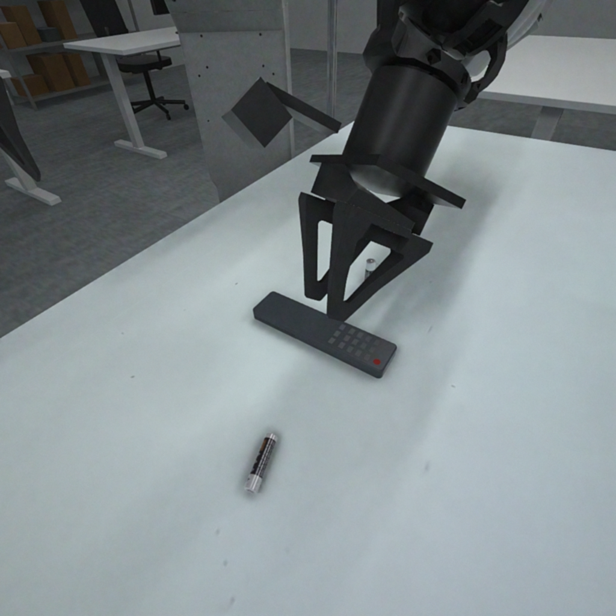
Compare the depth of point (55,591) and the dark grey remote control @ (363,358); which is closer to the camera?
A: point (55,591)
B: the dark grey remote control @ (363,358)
A
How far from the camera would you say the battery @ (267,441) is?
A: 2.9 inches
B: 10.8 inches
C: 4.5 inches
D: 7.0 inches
B
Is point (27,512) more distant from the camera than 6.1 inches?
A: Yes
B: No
A
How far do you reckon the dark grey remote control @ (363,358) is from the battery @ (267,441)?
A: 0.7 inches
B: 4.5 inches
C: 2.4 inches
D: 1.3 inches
B
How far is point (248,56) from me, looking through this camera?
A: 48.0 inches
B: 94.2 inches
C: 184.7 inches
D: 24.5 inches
D
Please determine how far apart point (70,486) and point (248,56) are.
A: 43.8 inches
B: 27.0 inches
B
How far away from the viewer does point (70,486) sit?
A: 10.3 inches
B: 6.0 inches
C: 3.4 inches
A
